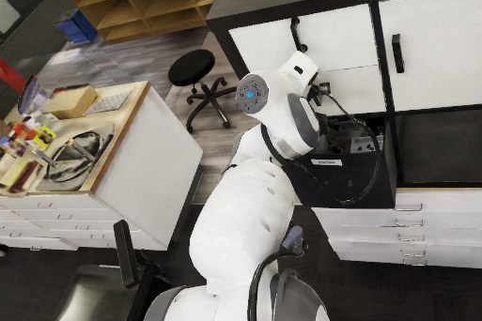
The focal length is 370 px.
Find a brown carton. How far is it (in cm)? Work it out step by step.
Pixel: (83, 94)
Opposite edges: (42, 106), (96, 98)
Size in pixels = sqrt((96 - 42)^2 + (106 - 98)^2) = 55 px
True size ≈ 33.0 cm
Depth = focal length * true size / size in pixels = 370 * 33.0 / 55 = 222.0 cm
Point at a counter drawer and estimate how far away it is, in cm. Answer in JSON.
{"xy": [468, 220], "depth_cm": 139.7}
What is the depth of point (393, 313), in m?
1.849
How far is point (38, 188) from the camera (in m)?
2.000
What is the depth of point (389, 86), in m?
0.925
